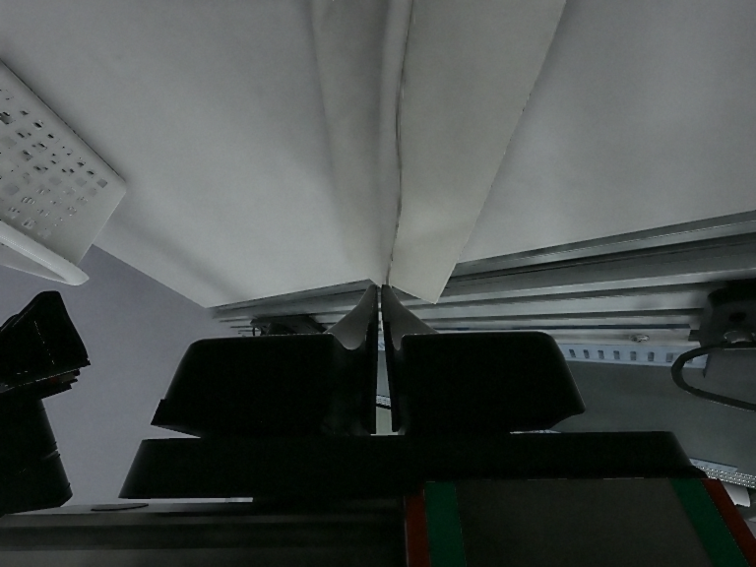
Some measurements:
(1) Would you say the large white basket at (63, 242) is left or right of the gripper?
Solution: Confirmed: left.
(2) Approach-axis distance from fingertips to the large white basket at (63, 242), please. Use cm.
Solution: Around 7.7 centimetres to go.
